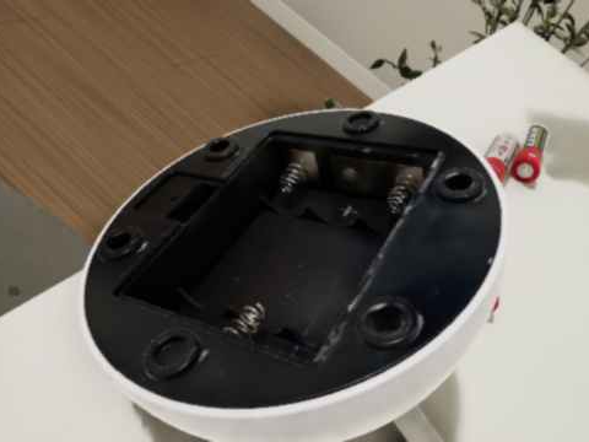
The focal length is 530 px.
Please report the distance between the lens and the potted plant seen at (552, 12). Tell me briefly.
66.2 centimetres.
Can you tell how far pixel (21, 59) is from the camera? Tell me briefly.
Maybe 129.0 centimetres.
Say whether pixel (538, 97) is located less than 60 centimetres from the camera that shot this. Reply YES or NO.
YES
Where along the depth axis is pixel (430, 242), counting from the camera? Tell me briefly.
Roughly 9.4 centimetres.
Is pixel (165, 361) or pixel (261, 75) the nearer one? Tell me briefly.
Pixel (165, 361), I think.
